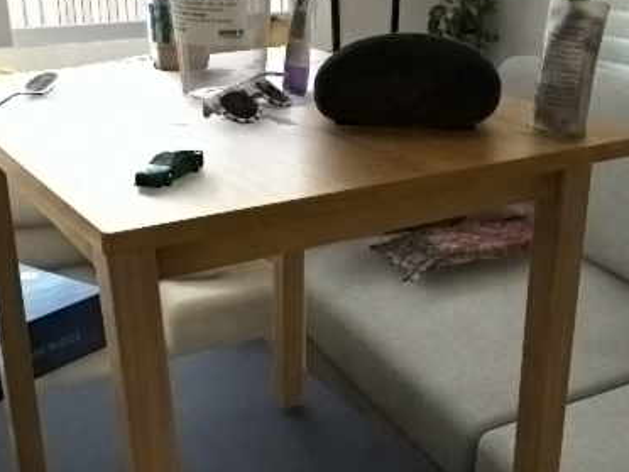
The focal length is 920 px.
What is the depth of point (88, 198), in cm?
65.4
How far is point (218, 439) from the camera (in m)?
1.37
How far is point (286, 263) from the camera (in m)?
1.33
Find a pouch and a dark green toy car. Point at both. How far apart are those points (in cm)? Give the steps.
Pouch: at (574, 27), depth ≈ 76.1 cm
Dark green toy car: at (166, 164), depth ≈ 67.8 cm
Offset across the image ≈ 35.2 cm
Depth offset = 76.1 - 67.8 = 8.3 cm
Straight-line distance = √(offset across the image² + depth offset²) = √(35.2² + 8.3²) = 36.2 cm
